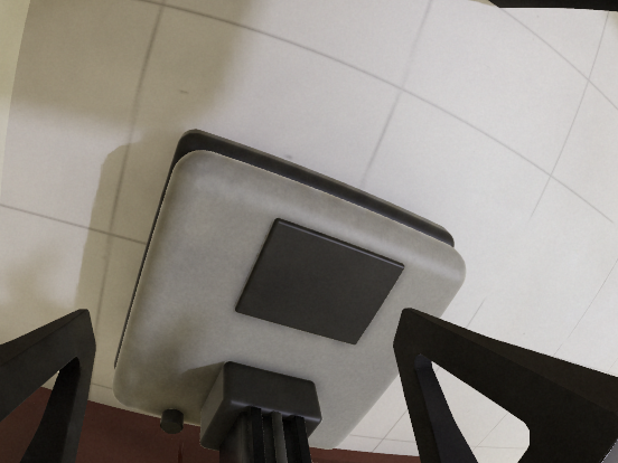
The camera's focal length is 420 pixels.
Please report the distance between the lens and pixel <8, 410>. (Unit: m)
From the viewpoint of this photo, pixel <8, 410> is 0.054 m away.
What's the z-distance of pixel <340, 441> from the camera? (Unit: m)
Pixel <340, 441> is at a depth of 0.743 m.
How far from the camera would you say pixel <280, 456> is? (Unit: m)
The z-distance from the camera to pixel <280, 456> is 0.479 m.
